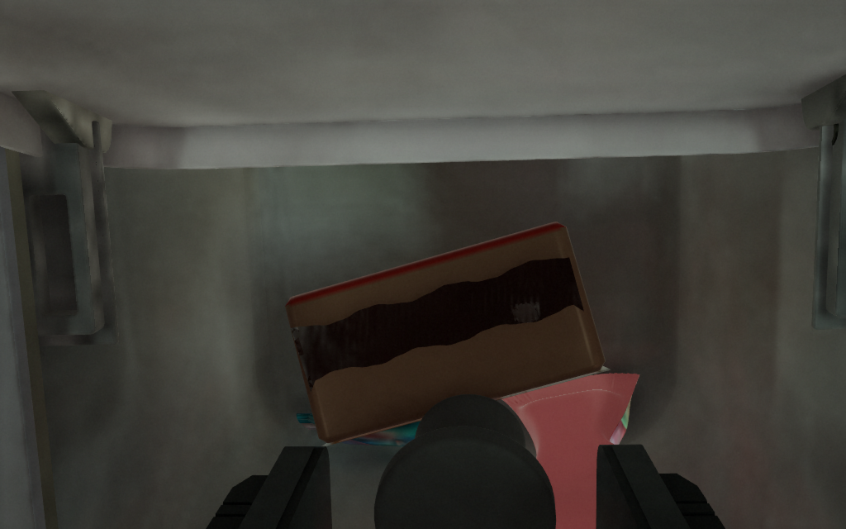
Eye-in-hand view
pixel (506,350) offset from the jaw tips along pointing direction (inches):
1.2
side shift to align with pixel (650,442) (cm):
5.6 right
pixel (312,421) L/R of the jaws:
left
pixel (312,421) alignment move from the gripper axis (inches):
1.8 left, then 1.2 down
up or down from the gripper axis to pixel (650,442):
down
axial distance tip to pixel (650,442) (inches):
4.8
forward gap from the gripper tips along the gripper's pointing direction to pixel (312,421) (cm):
12.8
